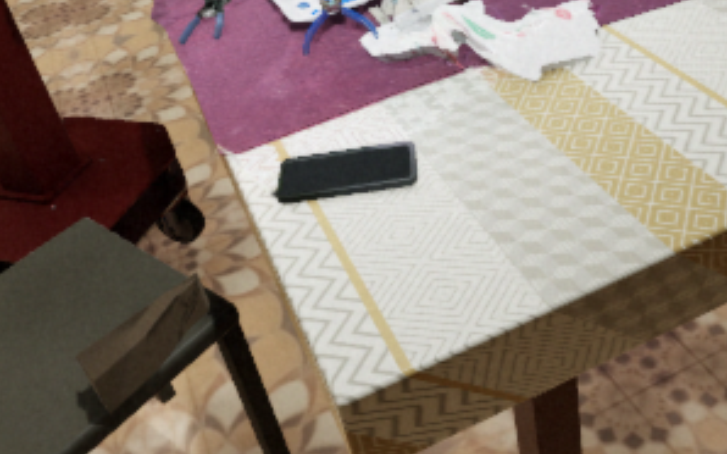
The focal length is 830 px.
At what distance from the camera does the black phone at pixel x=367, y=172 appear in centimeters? 93.1 centimeters
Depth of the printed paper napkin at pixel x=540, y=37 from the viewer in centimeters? 108.0 centimeters
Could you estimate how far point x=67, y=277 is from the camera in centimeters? 144.4 centimeters
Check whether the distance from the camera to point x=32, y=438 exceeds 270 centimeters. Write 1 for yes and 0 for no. 0
